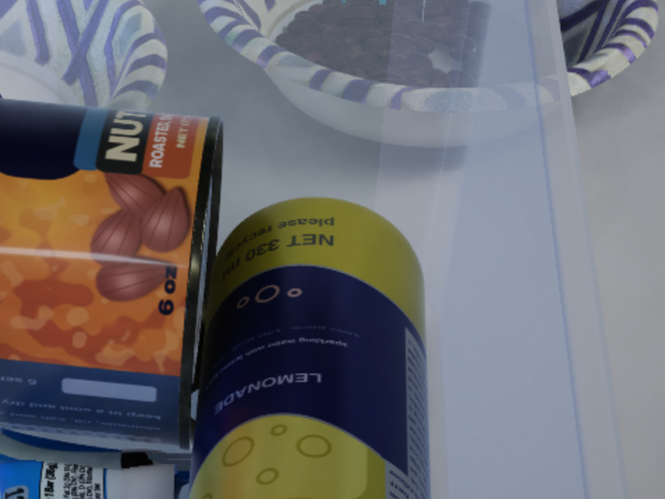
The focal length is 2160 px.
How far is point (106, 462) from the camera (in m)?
0.547
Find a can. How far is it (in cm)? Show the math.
Pixel: (124, 358)
Endpoints: (65, 434), (103, 107)
Apparent size = √((103 − 65)² + (434 − 107)²) = 329 px
Real size ≈ 8.1 cm
Depth = focal length × real size ÷ apparent size = 2160 × 8.1 ÷ 329 = 53.2 cm
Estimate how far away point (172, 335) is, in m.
0.511
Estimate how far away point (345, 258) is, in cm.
53.7
